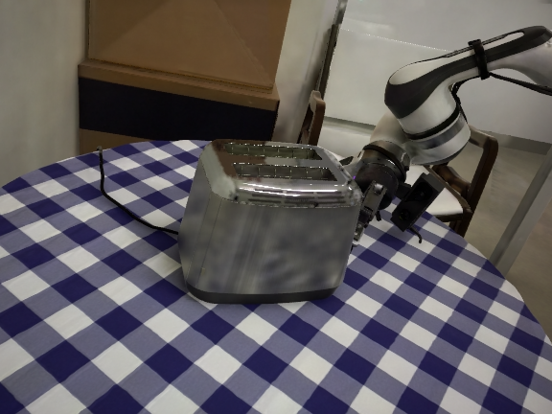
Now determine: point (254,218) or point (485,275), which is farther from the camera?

point (485,275)

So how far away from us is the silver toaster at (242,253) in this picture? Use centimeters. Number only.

64

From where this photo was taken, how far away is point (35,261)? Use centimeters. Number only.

67

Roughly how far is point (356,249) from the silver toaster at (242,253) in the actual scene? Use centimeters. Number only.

30

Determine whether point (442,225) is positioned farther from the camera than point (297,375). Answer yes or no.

yes

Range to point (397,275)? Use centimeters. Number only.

83

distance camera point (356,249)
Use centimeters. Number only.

87

